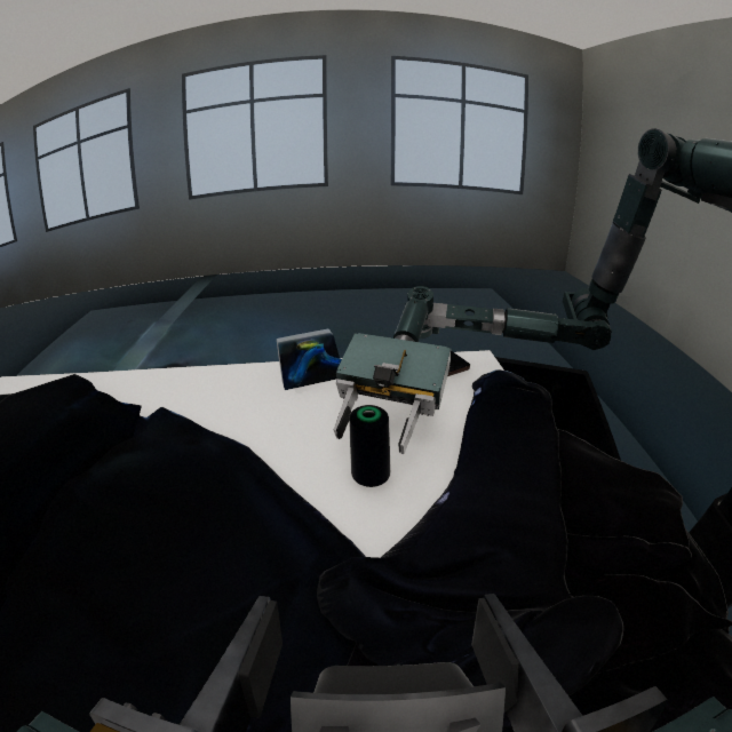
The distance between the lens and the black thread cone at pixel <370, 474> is 474 mm.
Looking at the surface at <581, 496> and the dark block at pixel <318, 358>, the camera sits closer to the surface at <581, 496>.
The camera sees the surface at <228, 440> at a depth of 551 mm.
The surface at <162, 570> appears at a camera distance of 334 mm.
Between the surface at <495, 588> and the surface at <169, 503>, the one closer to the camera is the surface at <495, 588>.
